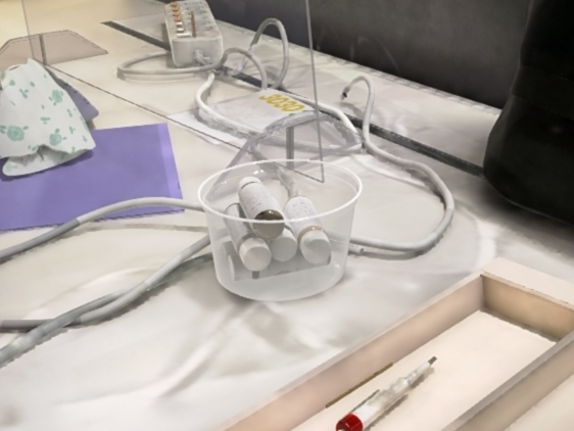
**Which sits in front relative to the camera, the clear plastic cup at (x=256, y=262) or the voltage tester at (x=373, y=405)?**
Of the clear plastic cup at (x=256, y=262) and the voltage tester at (x=373, y=405), nearest the camera position is the voltage tester.

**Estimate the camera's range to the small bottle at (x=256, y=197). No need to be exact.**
The picture puts the small bottle at (x=256, y=197) at a depth of 66 cm.

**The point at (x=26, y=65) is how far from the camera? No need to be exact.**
The point at (x=26, y=65) lies at roughly 91 cm from the camera.

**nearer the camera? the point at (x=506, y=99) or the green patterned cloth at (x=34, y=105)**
In this photo, of the point at (x=506, y=99) and the green patterned cloth at (x=34, y=105), the one closer to the camera is the green patterned cloth at (x=34, y=105).

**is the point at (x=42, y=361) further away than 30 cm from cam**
yes

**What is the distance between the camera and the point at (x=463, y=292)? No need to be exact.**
From where the picture was taken, the point at (x=463, y=292) is about 61 cm away.

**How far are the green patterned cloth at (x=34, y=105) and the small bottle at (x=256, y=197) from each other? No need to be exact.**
Measured in 3D, the distance from the green patterned cloth at (x=34, y=105) to the small bottle at (x=256, y=197) is 35 cm.

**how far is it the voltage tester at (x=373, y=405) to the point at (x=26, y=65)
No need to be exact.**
Taking depth into account, the voltage tester at (x=373, y=405) and the point at (x=26, y=65) are 57 cm apart.

